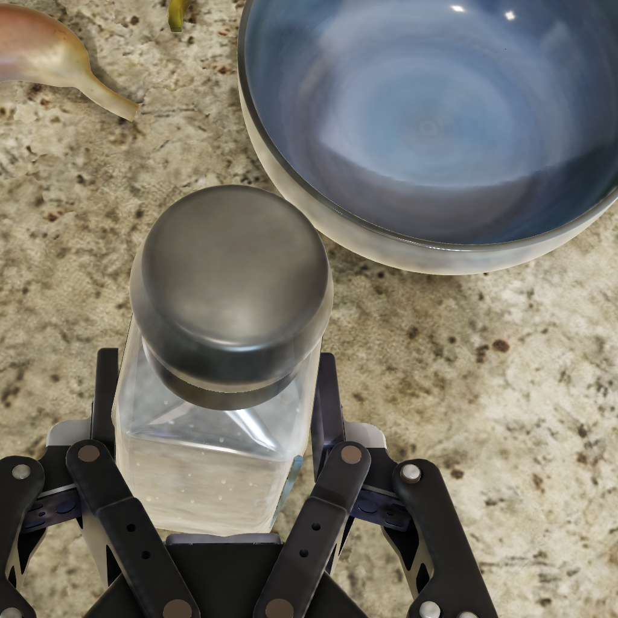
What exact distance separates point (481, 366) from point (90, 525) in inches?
9.16

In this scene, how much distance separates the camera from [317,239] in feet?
0.890

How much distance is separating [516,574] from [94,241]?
0.762 feet

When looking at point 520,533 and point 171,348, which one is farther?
point 520,533

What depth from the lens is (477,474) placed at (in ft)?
1.517

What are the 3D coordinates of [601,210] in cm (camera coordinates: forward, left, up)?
(44.1, -11.9, 4.0)

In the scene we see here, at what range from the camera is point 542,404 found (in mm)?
478

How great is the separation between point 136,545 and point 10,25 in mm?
296

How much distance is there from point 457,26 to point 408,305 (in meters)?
0.150

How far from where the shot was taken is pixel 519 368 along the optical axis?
1.587 ft

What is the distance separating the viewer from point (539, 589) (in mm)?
446

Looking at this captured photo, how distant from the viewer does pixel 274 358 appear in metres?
0.264

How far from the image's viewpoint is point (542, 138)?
0.521 m

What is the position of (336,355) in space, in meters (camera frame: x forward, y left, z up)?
(0.477, -0.012, -0.020)

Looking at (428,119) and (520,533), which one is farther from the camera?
(428,119)

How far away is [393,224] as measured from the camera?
0.495 metres

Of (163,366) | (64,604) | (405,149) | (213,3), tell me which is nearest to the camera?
(163,366)

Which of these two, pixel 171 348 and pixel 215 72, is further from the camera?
pixel 215 72

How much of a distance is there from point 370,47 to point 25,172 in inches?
6.94

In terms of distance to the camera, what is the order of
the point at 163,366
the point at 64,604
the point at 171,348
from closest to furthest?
the point at 171,348
the point at 163,366
the point at 64,604

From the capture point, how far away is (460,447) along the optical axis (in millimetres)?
466

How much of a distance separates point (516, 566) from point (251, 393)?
20.6 centimetres

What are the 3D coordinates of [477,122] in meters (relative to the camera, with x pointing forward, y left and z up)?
(0.520, -0.080, 0.089)
